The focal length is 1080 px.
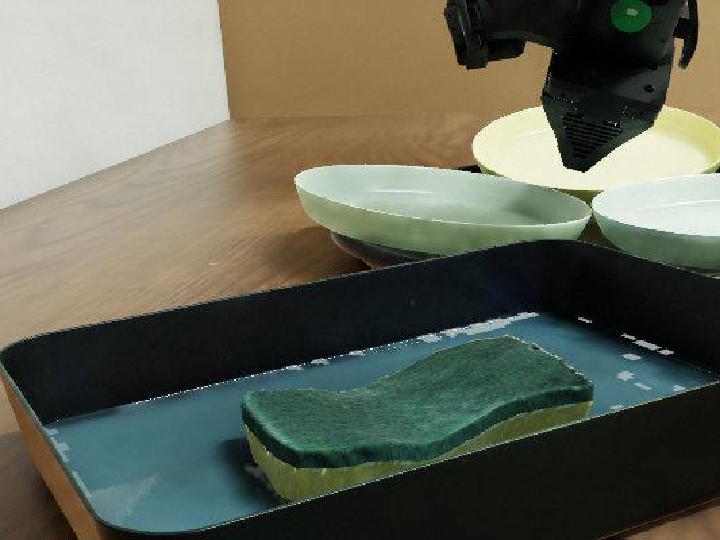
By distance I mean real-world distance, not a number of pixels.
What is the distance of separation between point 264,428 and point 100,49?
815mm

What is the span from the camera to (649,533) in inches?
12.92

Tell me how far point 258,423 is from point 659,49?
1.230 ft

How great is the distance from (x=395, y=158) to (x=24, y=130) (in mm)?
343

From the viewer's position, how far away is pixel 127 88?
113.8 cm

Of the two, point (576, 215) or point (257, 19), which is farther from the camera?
point (257, 19)

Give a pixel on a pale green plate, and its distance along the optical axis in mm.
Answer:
(385,193), 750 mm

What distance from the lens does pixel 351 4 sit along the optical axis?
1.352m

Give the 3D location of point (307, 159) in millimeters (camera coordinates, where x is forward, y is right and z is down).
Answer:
(1064, -52, -109)

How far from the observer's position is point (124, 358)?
1.389 feet

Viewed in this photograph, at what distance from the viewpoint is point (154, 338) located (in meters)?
0.428

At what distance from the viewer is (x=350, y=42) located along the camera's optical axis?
4.483 feet

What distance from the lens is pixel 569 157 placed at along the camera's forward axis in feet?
2.276

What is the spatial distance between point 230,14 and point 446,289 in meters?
0.994

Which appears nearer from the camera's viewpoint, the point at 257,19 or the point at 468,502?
the point at 468,502

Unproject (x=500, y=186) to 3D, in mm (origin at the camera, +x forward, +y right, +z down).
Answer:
(749, 97, -58)

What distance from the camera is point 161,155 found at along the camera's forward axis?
1150mm

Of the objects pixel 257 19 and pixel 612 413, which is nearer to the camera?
pixel 612 413
